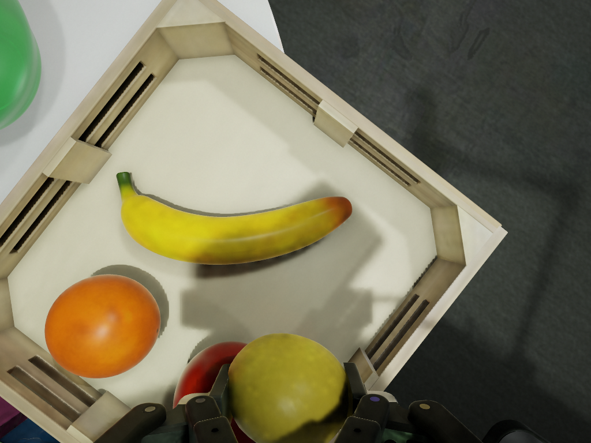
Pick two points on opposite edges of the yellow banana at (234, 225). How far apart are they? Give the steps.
Actual size ≈ 14.8 cm
Edge pixels: (120, 213), (325, 236)
Size in pixels = √((325 - 120)² + (236 - 213)²) = 206 px
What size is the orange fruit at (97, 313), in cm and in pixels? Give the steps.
Actual size ≈ 6.8 cm
Edge pixels: (86, 278), (118, 374)
Size in pixels = √((118 - 86)² + (374 - 278)²) = 101 px
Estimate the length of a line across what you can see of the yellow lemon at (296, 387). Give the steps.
Actual size ≈ 5.6 cm
Edge pixels: (228, 387), (348, 387)
Size in pixels = 348 - 228 = 120 px
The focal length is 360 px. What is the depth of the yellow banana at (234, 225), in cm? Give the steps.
Depth = focal length · actual size / size in pixels = 360 · 14.8 / 206 = 25.9 cm
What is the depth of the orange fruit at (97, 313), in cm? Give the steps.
Depth = focal length · actual size / size in pixels = 360 · 6.8 / 101 = 24.2 cm
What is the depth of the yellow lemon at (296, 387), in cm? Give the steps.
Depth = focal length · actual size / size in pixels = 360 · 5.6 / 120 = 16.8 cm
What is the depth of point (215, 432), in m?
0.12
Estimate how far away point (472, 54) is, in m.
1.04
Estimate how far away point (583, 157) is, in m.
1.05
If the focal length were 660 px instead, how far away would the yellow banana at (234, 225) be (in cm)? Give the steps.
Depth = focal length · actual size / size in pixels = 660 · 14.8 / 206 = 47.4 cm
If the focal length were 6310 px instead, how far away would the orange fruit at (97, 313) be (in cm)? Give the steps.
Depth = focal length · actual size / size in pixels = 6310 · 6.8 / 101 = 424.8 cm
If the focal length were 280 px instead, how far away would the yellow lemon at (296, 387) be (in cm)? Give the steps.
Depth = focal length · actual size / size in pixels = 280 · 5.6 / 120 = 13.1 cm
